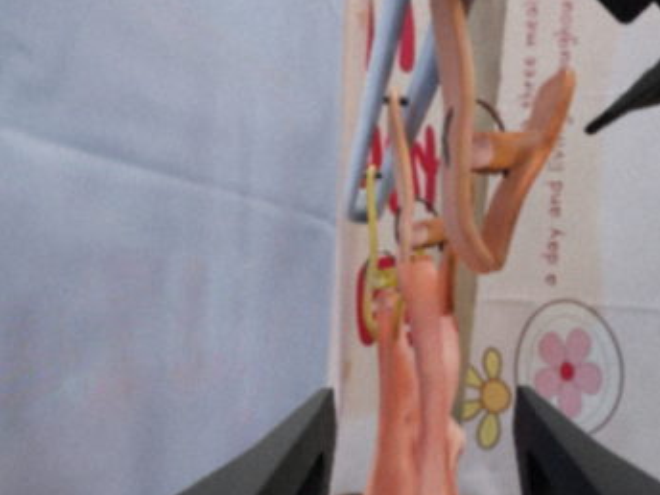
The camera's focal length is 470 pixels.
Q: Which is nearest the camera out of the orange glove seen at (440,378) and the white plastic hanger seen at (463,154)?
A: The white plastic hanger.
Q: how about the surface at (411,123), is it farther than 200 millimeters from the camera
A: No.
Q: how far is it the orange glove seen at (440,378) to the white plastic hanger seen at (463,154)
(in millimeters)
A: 59 millimeters.
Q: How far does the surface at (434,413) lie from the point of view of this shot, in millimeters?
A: 116 millimeters.
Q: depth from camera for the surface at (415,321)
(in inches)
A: 4.5 inches.
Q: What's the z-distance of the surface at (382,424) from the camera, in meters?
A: 0.170 meters.
